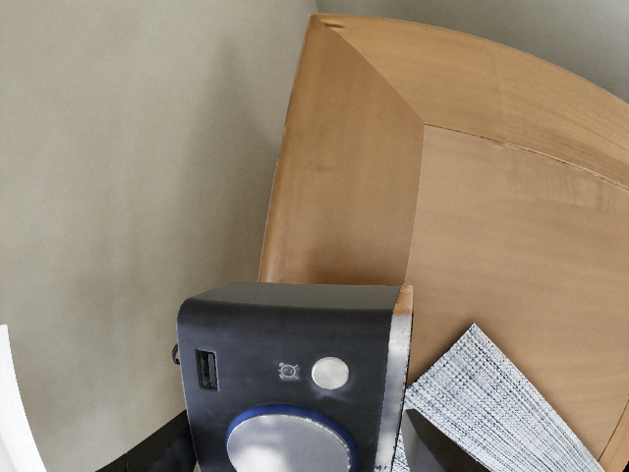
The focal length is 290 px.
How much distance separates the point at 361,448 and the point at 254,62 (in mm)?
316

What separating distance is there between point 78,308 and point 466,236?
0.707 ft

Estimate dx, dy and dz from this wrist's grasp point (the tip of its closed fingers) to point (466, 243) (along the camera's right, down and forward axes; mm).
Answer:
(90, -63, 59)

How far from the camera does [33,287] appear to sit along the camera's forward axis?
0.085 metres

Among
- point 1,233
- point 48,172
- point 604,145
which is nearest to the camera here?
point 1,233

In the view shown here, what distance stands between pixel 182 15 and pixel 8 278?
179 mm

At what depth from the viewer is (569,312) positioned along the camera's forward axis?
0.456 ft

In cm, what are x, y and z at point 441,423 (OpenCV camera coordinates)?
(8.1, 12.0, 14.8)

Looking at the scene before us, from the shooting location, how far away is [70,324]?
10.8 cm

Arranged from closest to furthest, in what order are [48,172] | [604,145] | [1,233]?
1. [1,233]
2. [48,172]
3. [604,145]

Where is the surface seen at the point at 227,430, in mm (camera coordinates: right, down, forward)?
(-28, 62, 76)

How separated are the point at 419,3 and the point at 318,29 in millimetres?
361

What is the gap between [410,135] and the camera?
0.511 ft

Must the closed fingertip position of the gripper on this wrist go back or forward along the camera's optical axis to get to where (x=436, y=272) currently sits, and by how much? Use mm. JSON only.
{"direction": "forward", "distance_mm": 62}

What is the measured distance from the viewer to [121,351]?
14.8 centimetres

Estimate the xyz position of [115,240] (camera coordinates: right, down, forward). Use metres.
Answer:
(-0.112, 0.002, 0.139)

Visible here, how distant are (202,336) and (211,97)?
0.196m

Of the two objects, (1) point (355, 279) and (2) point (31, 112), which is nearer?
(2) point (31, 112)

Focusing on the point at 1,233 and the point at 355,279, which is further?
the point at 355,279

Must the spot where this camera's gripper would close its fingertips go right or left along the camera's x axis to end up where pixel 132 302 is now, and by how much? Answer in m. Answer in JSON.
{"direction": "left", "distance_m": 0.113}

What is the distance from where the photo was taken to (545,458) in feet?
0.433

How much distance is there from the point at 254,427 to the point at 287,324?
35mm

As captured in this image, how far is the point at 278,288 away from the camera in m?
0.113

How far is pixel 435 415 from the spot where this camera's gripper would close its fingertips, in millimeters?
107

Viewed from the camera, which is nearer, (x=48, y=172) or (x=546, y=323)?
(x=48, y=172)

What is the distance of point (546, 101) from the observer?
0.461 feet

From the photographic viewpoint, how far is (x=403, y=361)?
0.235ft
